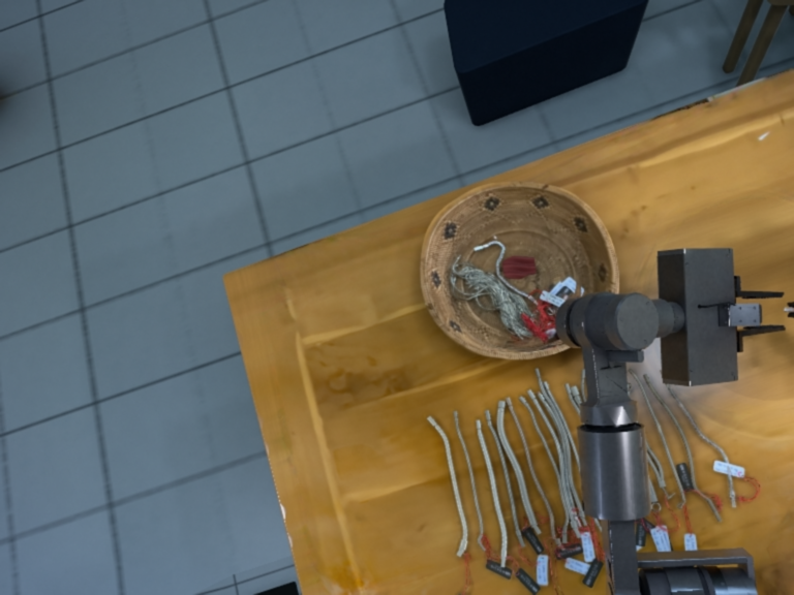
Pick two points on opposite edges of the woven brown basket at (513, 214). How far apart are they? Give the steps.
True size ≈ 29.0 cm
Opposite edges: (419, 270), (617, 270)
Size in pixels = 617 - 419 = 198 px
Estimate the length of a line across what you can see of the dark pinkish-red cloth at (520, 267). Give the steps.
True size ≈ 5.0 cm
Opposite edges: (502, 267), (535, 267)
Size in pixels = 535 - 502 = 33 px
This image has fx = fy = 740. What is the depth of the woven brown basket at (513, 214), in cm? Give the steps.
Depth = focal length × true size / size in pixels = 740 × 29.0 / 198 = 108.4 cm
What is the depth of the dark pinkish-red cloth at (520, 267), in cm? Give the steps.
Depth = focal length × true size / size in pixels = 740 × 5.0 / 33 = 112.1 cm
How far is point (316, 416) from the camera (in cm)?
112.2
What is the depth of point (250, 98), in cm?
229.7
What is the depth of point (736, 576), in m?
0.77
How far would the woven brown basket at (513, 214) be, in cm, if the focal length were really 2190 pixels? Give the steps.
Depth = focal length × true size / size in pixels = 2190 × 29.0 / 198 = 320.8 cm
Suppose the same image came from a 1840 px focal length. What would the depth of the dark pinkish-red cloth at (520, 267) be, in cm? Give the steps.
Depth = focal length × true size / size in pixels = 1840 × 5.0 / 33 = 278.8 cm
